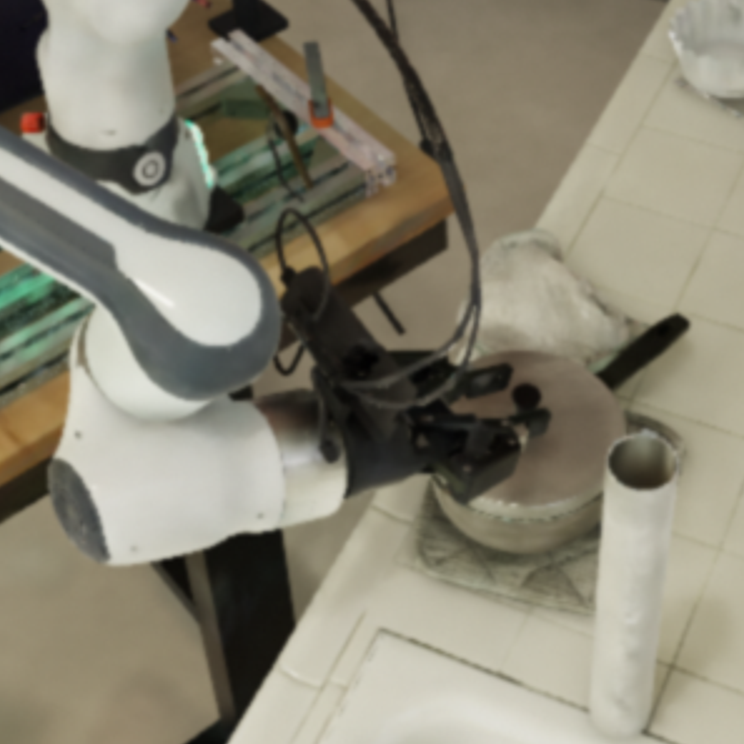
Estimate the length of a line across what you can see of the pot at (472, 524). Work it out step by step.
Actual size ≈ 11.5 cm
Edge pixels: (445, 512), (595, 525)
Apparent size = sqrt((595 - 445)^2 + (525 - 512)^2) = 151 px
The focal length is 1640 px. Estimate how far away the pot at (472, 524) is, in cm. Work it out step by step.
Distance from the camera = focal length * actual size / apparent size = 1640 * 11.5 / 151 = 124.9 cm
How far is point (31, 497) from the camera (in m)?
1.485
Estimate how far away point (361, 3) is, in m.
1.033
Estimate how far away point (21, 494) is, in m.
1.474
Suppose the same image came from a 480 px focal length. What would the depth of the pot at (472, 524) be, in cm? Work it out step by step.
Distance from the camera = focal length * actual size / apparent size = 480 * 11.5 / 151 = 36.6 cm
